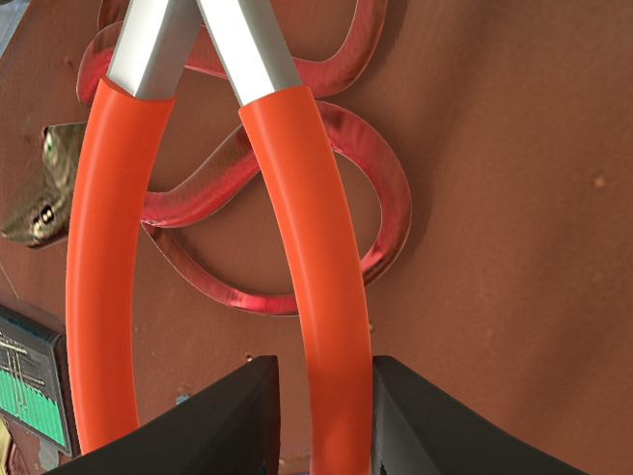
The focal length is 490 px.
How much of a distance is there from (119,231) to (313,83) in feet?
0.208

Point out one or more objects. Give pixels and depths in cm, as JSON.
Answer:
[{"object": "orange handled pliers", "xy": [295, 130], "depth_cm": 5.5}]

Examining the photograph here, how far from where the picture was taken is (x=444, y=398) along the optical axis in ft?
0.151

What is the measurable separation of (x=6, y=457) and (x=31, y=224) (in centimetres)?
17.7

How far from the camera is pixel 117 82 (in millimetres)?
62

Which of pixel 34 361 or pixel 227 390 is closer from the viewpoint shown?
pixel 227 390

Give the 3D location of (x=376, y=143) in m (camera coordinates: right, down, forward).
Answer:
(0.014, -0.021, 0.110)

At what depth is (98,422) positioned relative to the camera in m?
0.083

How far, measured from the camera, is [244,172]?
13.2cm

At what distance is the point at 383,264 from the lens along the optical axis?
0.390 ft

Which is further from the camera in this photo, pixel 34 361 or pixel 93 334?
pixel 34 361

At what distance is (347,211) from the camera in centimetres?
6.1

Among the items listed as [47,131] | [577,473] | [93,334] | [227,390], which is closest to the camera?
[577,473]

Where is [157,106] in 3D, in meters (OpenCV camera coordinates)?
(-0.020, -0.017, 0.064)

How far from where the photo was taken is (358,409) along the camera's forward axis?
0.063 meters

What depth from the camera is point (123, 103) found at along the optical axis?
0.061 m

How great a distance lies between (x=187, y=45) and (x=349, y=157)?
0.056 metres

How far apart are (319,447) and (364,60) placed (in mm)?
82
